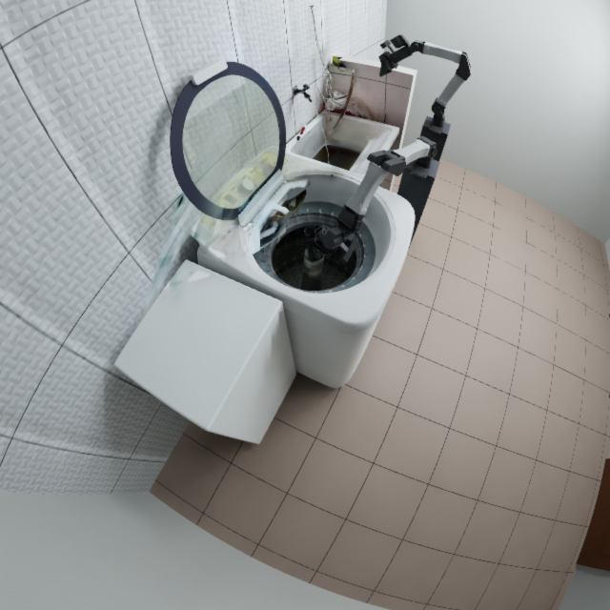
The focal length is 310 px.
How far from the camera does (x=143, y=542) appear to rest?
88.6cm

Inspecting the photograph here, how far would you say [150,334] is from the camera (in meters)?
0.949

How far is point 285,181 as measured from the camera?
123.3 centimetres

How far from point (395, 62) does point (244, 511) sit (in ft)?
8.062

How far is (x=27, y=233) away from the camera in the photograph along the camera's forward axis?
513 mm

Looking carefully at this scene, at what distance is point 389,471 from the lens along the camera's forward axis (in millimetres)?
1512

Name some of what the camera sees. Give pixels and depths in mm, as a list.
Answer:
- glass washing machine lid (227, 159): 950 mm

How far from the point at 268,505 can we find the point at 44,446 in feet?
3.830

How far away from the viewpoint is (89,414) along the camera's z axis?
895 millimetres

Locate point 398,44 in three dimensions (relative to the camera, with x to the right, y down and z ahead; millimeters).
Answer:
(445, -1236, 1074)

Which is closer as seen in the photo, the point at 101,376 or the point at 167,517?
the point at 101,376

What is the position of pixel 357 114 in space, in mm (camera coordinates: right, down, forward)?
(306, -1100, 1563)

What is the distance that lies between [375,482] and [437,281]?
1.385 metres

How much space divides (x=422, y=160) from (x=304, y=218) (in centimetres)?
59.5

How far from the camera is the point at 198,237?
1043mm

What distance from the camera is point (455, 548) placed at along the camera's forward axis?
1.255 m

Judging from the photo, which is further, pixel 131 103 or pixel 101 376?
pixel 101 376

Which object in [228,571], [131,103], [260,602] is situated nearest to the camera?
[131,103]
